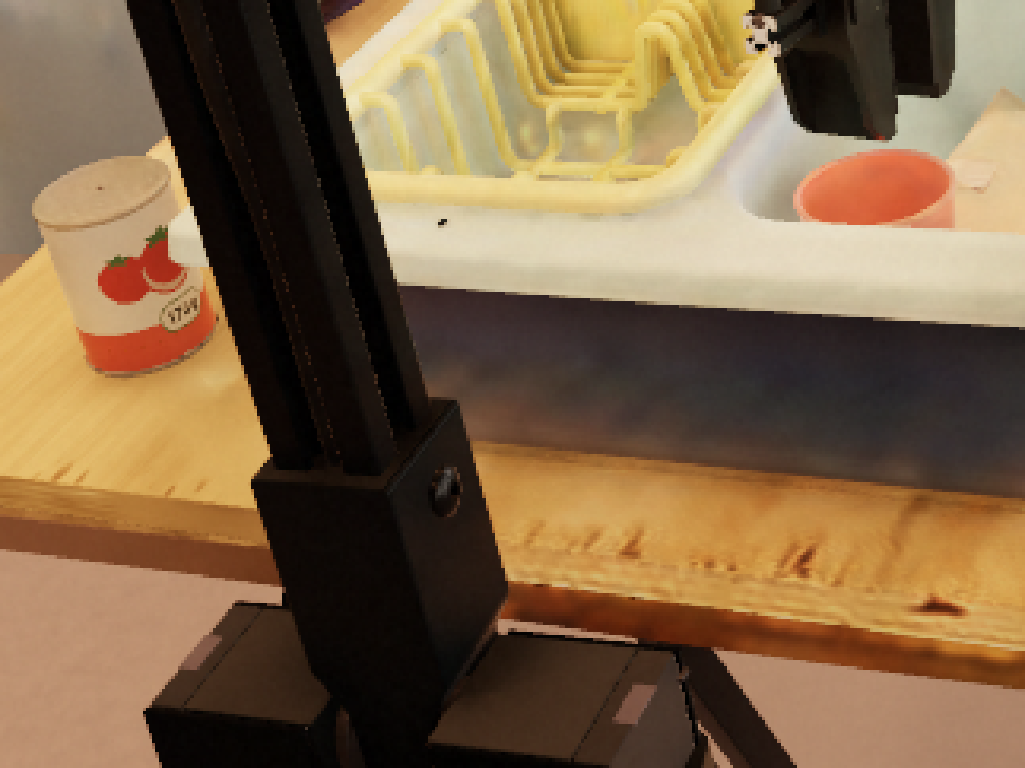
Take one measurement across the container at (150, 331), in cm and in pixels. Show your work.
Physical span ~ 7.1 cm
Opposite edges: (91, 165), (164, 368)
Apparent span = sqrt((164 - 91)**2 + (368 - 165)**2) = 216 px
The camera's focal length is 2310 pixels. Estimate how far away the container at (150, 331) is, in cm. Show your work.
Depth = focal length * physical span / apparent span = 2310 * 7.1 / 216 = 75.9 cm
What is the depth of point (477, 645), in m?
0.39
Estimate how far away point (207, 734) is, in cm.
39.4
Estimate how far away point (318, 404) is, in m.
0.37
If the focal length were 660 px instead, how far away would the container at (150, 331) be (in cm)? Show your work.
Depth = focal length * physical span / apparent span = 660 * 7.1 / 216 = 21.7 cm
